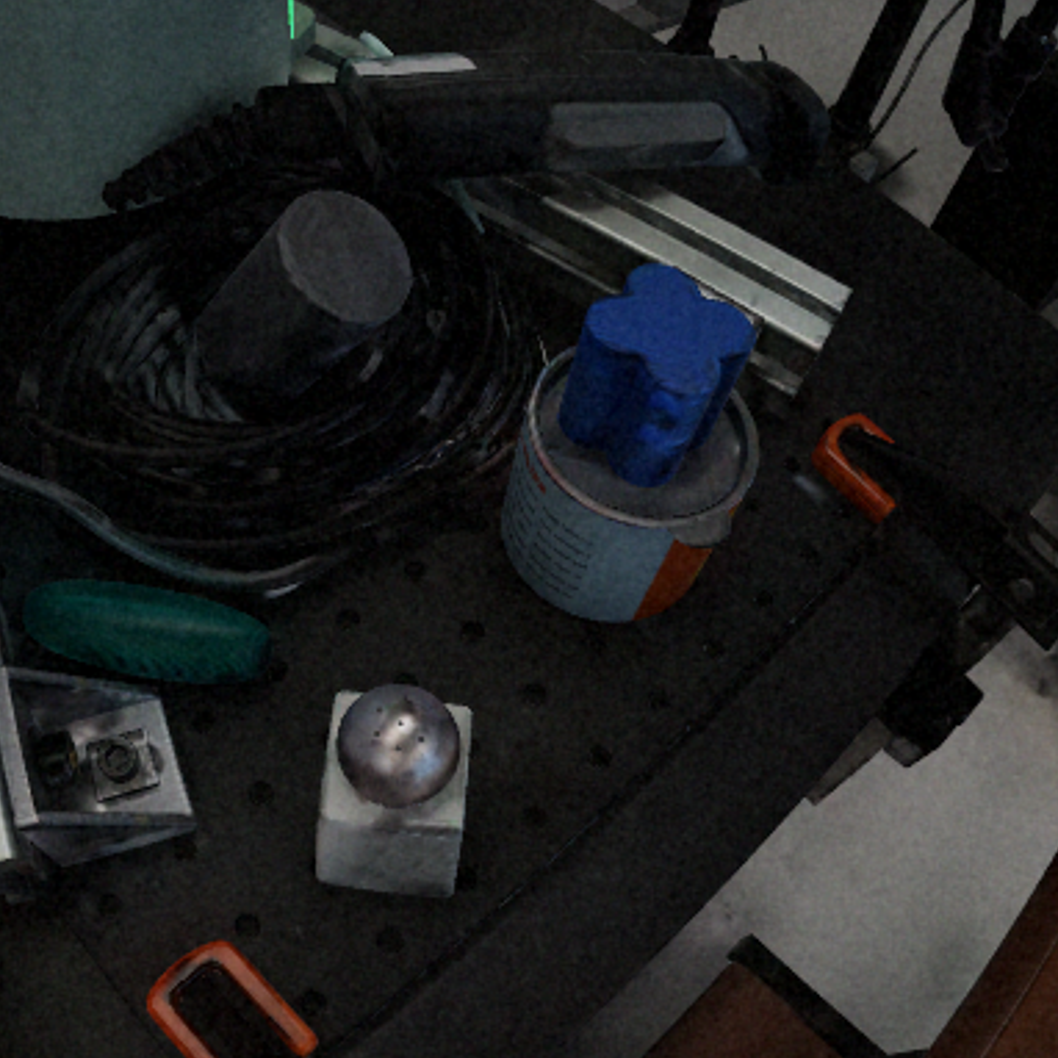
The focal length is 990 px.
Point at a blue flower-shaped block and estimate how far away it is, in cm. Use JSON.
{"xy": [635, 405], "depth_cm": 24.1}
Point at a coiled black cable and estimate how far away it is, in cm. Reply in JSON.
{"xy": [112, 452], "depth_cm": 24.0}
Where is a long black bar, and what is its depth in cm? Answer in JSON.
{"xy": [760, 131], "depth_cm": 37.2}
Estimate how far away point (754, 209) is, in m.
0.45
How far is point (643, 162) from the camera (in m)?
0.34
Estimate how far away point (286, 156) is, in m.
0.29
